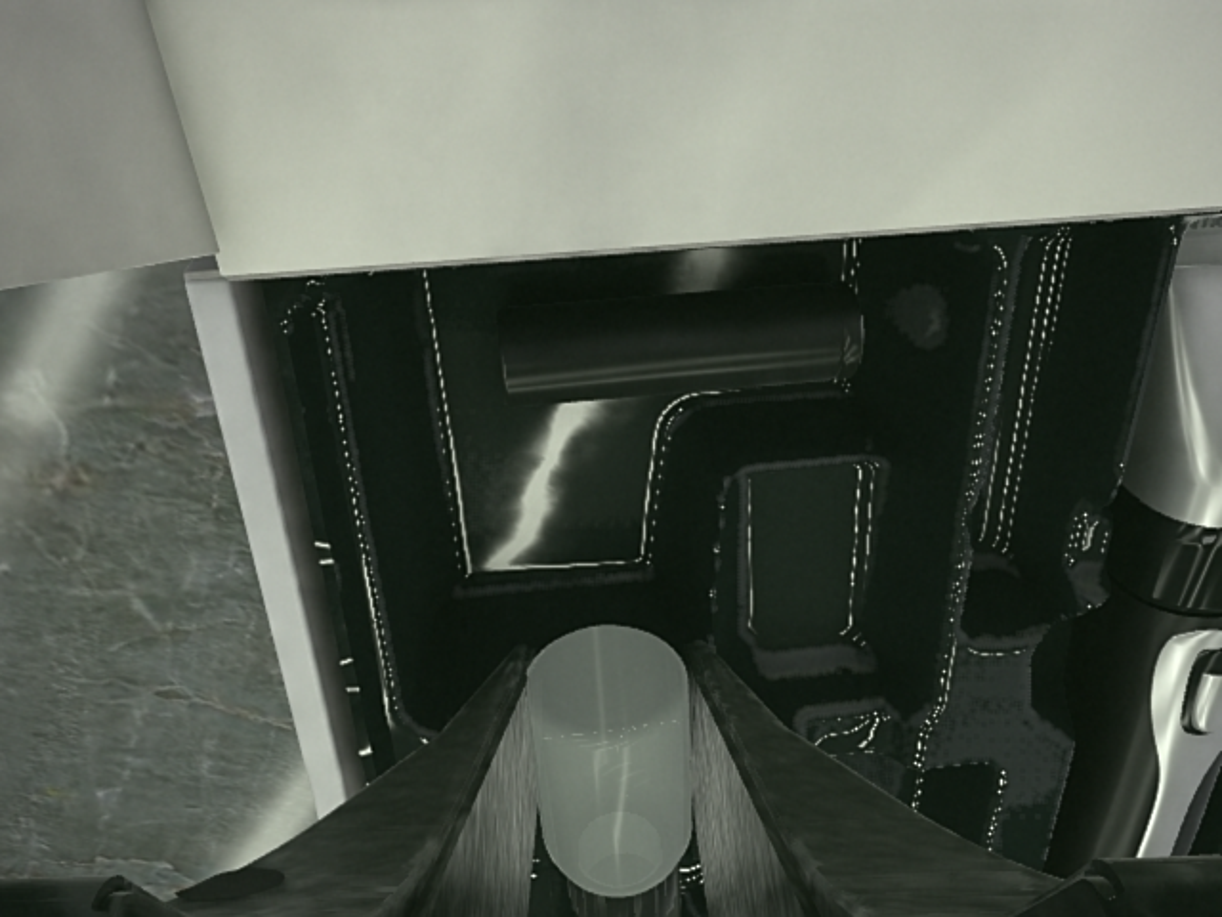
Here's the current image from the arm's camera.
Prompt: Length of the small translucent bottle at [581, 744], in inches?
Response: approximately 1.4 in

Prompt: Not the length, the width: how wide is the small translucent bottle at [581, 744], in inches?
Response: approximately 0.7 in

